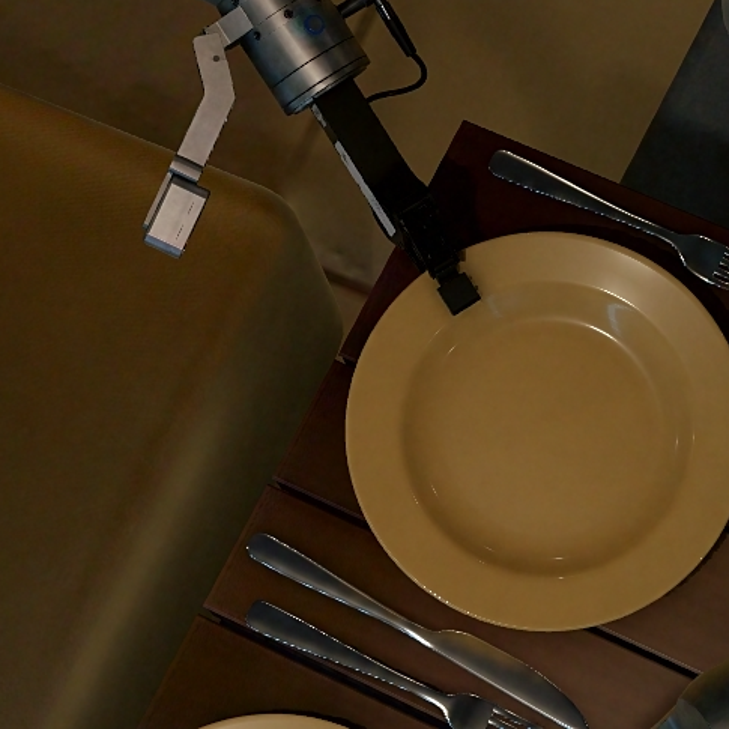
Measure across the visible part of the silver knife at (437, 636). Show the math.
Real size ~ 21.7 cm
Edges: (251, 536), (581, 714)
Apparent size = sqrt((581 - 251)**2 + (714 - 536)**2) = 375 px
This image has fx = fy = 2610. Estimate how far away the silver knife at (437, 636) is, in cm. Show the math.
Depth = focal length * real size / apparent size = 2610 * 21.7 / 375 = 151.0 cm
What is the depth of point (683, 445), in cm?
147.4
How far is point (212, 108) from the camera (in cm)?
146.0
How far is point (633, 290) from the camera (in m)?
1.483
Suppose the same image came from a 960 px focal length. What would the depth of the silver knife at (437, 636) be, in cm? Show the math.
Depth = focal length * real size / apparent size = 960 * 21.7 / 375 = 55.6 cm
